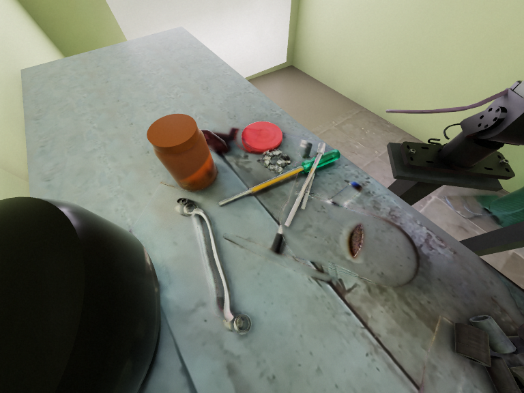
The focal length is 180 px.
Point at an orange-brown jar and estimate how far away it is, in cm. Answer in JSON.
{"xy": [187, 145], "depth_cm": 30.8}
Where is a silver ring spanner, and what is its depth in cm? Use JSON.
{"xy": [215, 250], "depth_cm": 31.9}
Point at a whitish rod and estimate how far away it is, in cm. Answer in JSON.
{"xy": [321, 146], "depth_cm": 40.7}
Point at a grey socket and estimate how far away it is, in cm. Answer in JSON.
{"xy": [482, 323], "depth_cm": 26.0}
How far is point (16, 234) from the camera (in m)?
0.18
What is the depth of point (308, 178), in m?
0.38
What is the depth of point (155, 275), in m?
0.28
